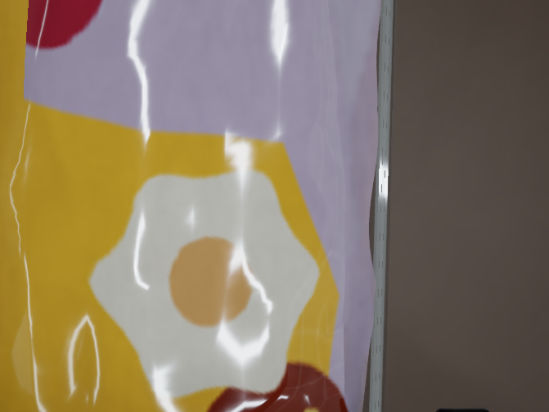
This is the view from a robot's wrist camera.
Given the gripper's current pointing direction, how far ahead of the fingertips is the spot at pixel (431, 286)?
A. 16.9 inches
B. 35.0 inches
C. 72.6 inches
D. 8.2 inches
D.
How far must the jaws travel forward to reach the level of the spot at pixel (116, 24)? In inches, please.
0.3 inches
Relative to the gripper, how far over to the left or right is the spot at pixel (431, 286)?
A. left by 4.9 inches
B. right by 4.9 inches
B.
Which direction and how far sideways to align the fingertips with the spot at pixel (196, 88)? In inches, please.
right by 0.2 inches
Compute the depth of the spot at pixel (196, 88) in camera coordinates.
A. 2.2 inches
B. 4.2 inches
B.
